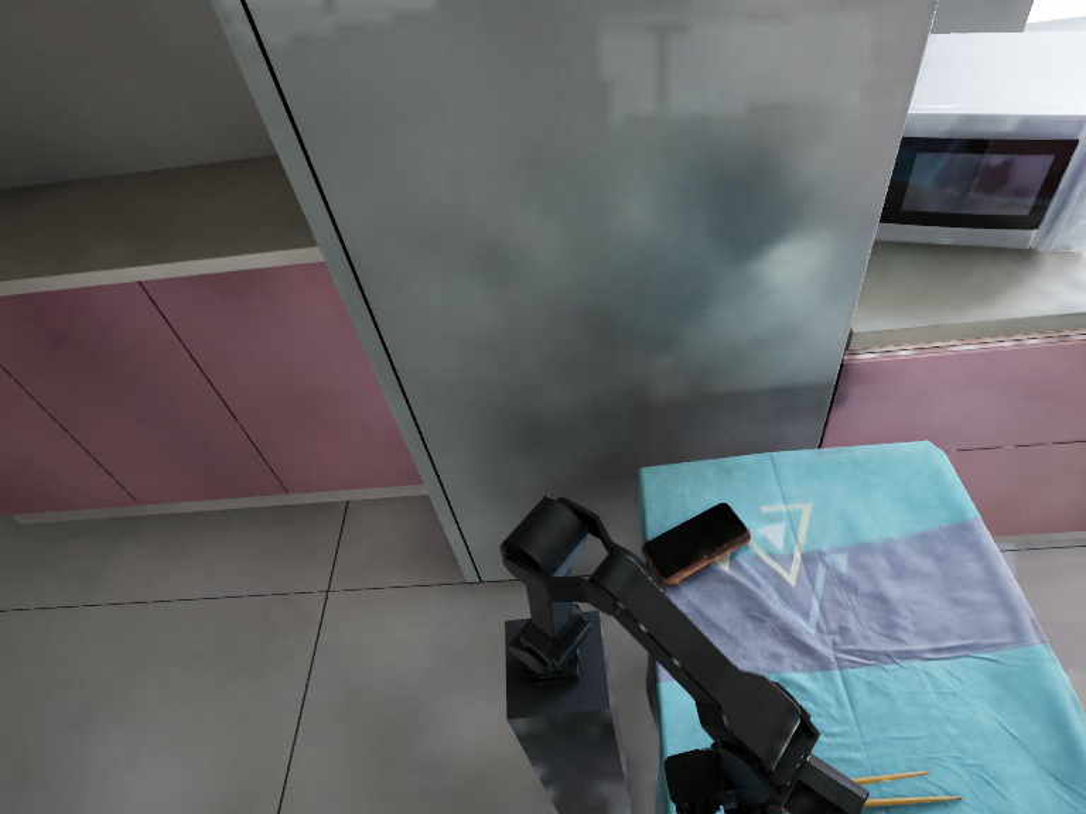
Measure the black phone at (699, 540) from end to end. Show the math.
Real span ≈ 15.7 cm
Endpoints: (652, 568), (739, 518)
Apparent span = √((739 − 652)² + (568 − 518)²) = 100 px
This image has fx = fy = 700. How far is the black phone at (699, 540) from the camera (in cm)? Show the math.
Distance from the camera = focal length × real span ÷ apparent span = 700 × 15.7 ÷ 100 = 109.9 cm
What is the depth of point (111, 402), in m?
1.767
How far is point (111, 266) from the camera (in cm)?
145.1
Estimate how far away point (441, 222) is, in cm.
101.7
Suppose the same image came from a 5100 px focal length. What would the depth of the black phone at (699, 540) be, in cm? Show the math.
Distance from the camera = focal length × real span ÷ apparent span = 5100 × 15.7 ÷ 100 = 800.7 cm
